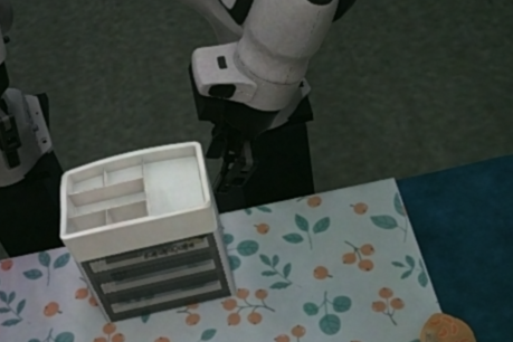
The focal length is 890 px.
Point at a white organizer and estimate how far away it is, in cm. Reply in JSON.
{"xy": [168, 258], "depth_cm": 132.5}
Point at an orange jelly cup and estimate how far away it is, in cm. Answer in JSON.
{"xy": [446, 338], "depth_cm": 126.1}
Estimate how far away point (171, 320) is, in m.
1.427
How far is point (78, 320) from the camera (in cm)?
146.0
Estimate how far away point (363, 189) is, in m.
1.510
